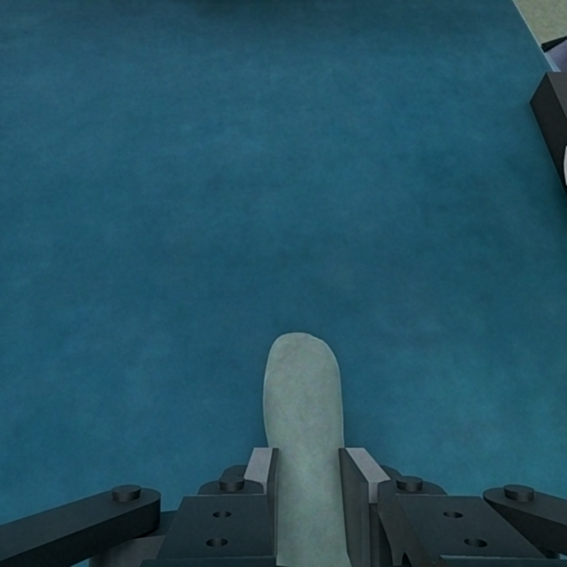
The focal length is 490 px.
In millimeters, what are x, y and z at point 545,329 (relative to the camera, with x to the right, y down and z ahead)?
(111, 20, 208)

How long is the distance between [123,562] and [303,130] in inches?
9.07

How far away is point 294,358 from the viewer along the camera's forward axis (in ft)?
0.47

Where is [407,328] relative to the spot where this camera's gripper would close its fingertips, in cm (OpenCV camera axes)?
(4.5, -3.6, 7.9)

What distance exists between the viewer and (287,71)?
293 mm

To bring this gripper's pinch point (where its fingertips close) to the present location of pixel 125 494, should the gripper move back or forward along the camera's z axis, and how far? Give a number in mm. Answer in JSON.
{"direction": "back", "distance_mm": 43}

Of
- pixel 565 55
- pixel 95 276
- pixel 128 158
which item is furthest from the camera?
pixel 565 55

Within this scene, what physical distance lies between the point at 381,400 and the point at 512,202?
4.97 inches

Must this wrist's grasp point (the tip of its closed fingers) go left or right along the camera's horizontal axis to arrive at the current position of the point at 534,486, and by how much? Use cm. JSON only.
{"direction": "right", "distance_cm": 8.3}

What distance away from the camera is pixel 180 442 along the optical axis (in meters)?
0.18

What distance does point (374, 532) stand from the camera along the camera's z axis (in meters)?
0.09

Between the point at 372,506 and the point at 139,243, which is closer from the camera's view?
the point at 372,506

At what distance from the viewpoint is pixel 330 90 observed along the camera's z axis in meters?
0.28

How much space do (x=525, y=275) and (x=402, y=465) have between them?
0.11m

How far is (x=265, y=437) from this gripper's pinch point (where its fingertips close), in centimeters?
5.7

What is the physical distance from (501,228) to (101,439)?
19.9 cm

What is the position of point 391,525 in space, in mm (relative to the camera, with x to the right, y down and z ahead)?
(17, 37, 76)

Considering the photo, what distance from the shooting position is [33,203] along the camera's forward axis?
0.777ft

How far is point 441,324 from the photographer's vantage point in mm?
208

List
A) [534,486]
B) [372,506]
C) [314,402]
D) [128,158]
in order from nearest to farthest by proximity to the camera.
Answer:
[372,506], [314,402], [534,486], [128,158]

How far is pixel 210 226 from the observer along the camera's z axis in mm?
232

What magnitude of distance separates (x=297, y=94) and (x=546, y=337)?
0.18 metres

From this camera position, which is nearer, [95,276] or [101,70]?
[95,276]

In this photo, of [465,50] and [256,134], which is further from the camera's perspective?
[465,50]

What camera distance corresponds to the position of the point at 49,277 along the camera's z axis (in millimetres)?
216

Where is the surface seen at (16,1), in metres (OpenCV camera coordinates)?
(-0.176, -0.186, 0.323)

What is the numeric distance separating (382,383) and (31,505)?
13.4 centimetres
